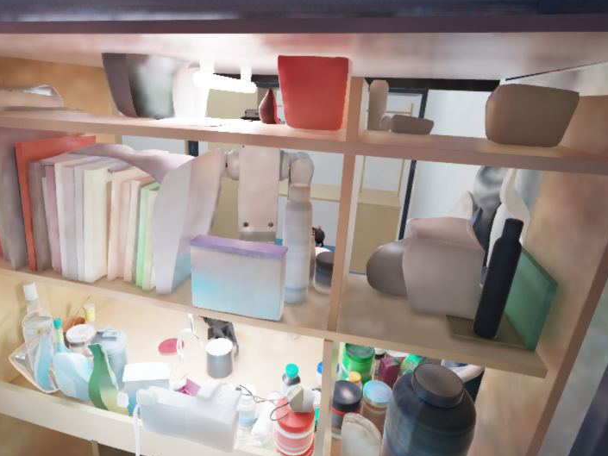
- Which object, the dark grey mug near x=216, y=369 or the dark bottle near x=502, y=252, has more distance to the camera?
A: the dark grey mug
B: the dark bottle
- A
- Tell me if the white box purple lid near x=241, y=281 is beyond 360 millimetres from the camera.
A: No
B: Yes
- B
- From the camera, how far is the book near x=36, y=169?
A: 478 millimetres
B: 756 millimetres
- B
- what depth is the spot at pixel x=115, y=75 at
A: 750 millimetres
B: 1224 millimetres
- A
- From the camera, how far is the spot at pixel x=217, y=341?
A: 1241 millimetres
B: 678 millimetres
- A
- Tell me the distance from the camera to the pinkish-grey storage box near x=451, y=241.
A: 1376 millimetres
B: 4623 millimetres
C: 2522 millimetres
D: 751 millimetres
- D
- What distance separates the pinkish-beige bottle near x=382, y=96 from the camera?
A: 3366 millimetres
B: 1598 millimetres
C: 360 millimetres
D: 759 millimetres
- D
